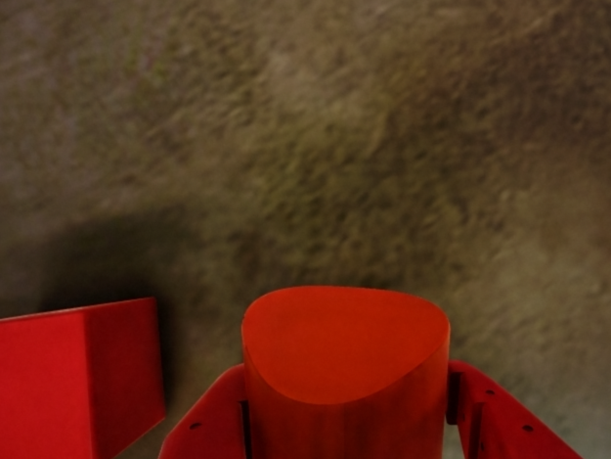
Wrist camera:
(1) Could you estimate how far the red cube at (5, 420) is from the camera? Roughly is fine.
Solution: 12 cm
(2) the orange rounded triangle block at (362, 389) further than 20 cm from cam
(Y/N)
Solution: N
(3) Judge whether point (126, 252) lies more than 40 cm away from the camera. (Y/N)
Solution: N
